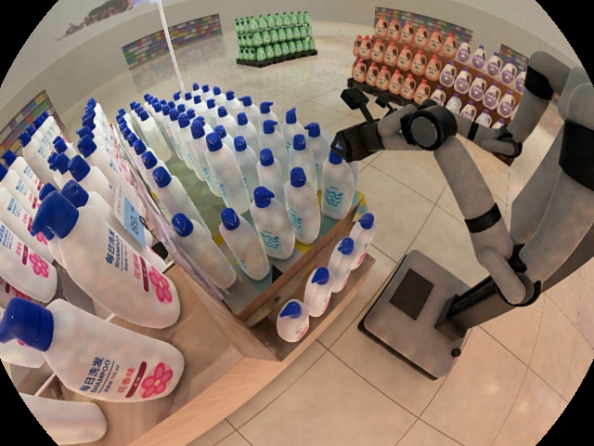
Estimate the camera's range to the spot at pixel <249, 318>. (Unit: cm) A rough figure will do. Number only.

66

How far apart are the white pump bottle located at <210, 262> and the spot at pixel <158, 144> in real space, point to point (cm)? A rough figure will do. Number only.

63

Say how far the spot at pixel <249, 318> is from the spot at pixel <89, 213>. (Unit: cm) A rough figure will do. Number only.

60

